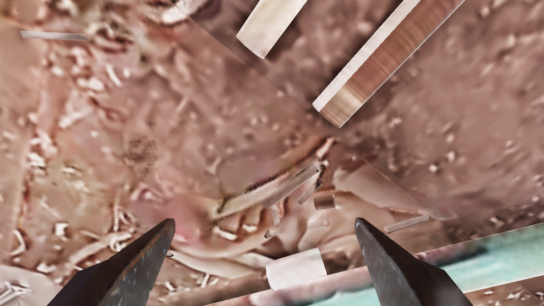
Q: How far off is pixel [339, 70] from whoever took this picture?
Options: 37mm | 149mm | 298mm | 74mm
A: 149mm
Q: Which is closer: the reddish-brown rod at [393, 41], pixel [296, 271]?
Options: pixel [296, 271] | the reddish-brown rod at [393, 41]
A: the reddish-brown rod at [393, 41]
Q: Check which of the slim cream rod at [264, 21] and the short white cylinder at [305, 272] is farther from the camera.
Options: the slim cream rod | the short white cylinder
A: the short white cylinder
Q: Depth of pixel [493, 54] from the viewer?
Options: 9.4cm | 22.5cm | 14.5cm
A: 14.5cm
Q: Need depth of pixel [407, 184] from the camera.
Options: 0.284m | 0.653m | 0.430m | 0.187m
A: 0.187m
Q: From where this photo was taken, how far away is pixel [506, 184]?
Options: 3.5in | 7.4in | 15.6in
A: 7.4in
